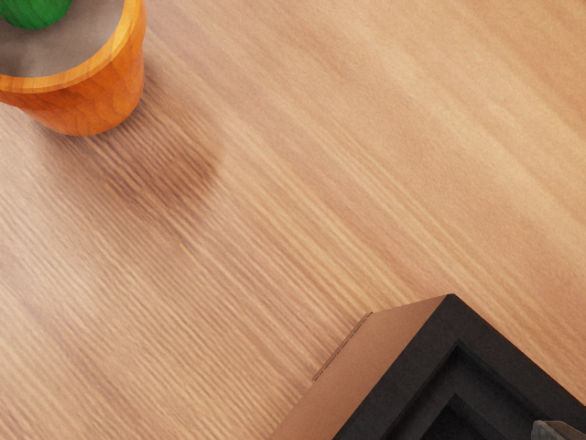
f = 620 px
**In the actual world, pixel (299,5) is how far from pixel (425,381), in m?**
0.165 metres

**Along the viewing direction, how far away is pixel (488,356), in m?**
0.126 metres

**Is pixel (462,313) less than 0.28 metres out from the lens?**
yep

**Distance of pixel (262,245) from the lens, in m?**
0.219 metres

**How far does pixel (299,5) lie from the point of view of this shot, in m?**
0.239 metres

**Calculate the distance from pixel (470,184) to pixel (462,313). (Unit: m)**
0.112 metres

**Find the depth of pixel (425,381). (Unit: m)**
0.124 metres

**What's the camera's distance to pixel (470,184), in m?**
0.230 metres

